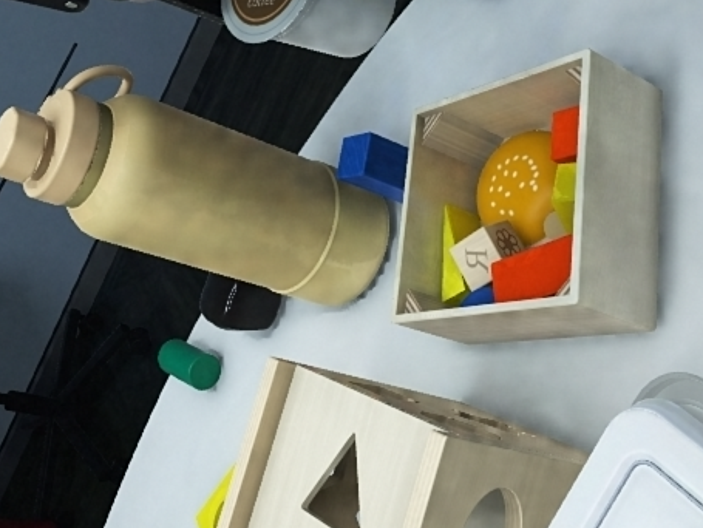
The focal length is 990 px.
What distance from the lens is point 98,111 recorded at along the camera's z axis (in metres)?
0.569

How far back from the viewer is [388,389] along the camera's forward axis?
0.525 metres

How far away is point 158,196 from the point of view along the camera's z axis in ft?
1.889

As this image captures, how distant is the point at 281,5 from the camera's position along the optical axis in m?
0.318

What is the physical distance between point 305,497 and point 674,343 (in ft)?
0.635

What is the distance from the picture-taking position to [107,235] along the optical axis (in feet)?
1.933

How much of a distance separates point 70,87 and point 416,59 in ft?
0.824

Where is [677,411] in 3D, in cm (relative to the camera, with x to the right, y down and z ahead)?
(10.7, 4.8, 33.5)

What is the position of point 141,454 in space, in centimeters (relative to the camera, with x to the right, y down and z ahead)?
(-18.6, 16.8, 88.0)

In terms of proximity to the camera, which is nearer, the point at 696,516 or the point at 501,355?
the point at 696,516

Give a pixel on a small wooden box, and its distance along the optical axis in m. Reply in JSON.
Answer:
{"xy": [632, 136], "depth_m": 0.510}

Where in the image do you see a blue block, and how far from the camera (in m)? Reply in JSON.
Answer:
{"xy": [380, 165], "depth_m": 0.632}

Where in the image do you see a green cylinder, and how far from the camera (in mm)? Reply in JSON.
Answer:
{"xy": [172, 362], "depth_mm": 817}

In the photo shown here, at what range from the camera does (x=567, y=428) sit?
530 millimetres

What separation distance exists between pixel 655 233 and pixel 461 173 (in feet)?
0.453

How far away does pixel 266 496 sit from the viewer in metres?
0.500

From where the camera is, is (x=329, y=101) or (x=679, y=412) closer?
(x=679, y=412)

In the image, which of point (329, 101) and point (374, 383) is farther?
point (329, 101)

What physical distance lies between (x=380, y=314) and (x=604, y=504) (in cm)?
34.0

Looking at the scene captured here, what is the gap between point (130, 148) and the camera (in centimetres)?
56.6

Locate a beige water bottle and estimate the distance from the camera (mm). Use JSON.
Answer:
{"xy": [286, 232], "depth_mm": 630}
